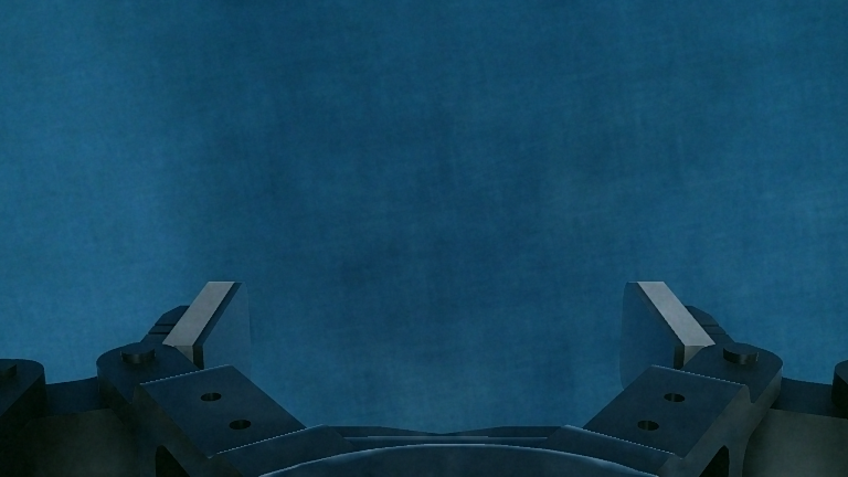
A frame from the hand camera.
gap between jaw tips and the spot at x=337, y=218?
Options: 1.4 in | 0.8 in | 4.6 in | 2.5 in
2.5 in
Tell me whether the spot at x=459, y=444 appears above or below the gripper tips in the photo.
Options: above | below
below
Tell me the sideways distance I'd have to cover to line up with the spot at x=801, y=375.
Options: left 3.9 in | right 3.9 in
right 3.9 in
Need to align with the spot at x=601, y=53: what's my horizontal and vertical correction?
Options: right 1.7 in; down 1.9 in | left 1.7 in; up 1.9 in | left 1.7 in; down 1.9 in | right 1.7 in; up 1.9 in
right 1.7 in; up 1.9 in
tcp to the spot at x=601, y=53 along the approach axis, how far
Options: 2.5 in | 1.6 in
2.5 in
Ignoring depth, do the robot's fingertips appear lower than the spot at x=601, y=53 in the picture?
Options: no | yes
yes
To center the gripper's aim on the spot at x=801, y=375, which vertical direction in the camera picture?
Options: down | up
down
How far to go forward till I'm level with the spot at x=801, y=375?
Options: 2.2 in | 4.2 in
2.2 in
